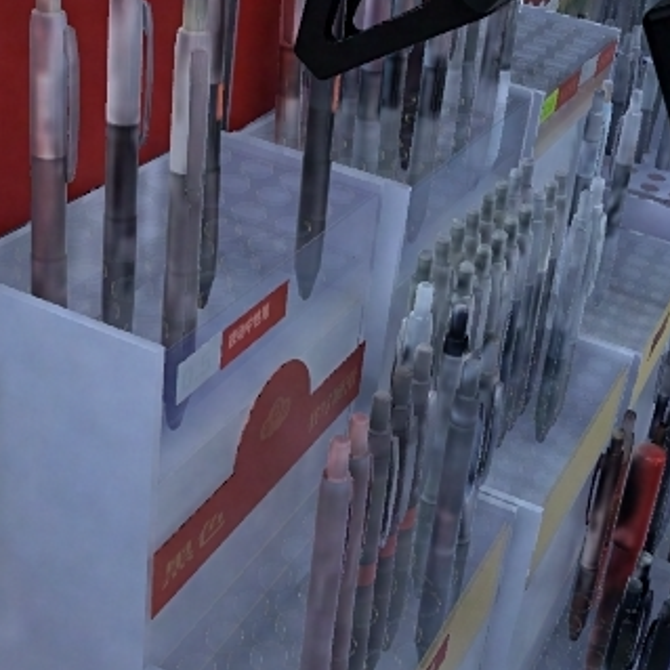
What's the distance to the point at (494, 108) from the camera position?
0.547 metres.
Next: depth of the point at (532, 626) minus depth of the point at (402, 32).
0.213 metres.
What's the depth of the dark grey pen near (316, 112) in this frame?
0.410 metres.
